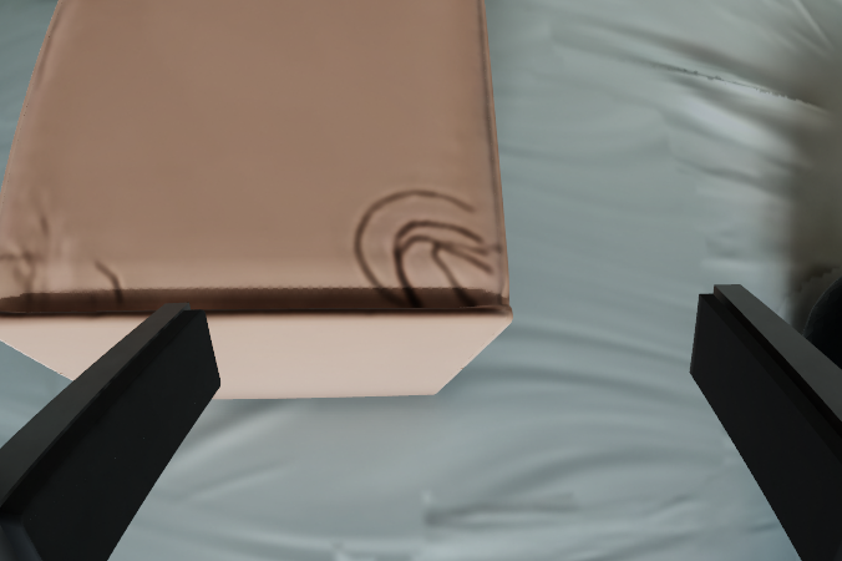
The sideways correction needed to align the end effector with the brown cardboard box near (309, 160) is 39 millimetres to the left.
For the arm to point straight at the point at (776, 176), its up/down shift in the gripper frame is 20 millimetres down.
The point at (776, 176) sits 333 millimetres from the gripper's fingertips.
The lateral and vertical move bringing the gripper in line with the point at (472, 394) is 2 millimetres to the right and 98 millimetres down.
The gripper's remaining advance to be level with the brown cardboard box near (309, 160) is 83 millimetres.
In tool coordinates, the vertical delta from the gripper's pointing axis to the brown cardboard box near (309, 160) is 13 millimetres up.
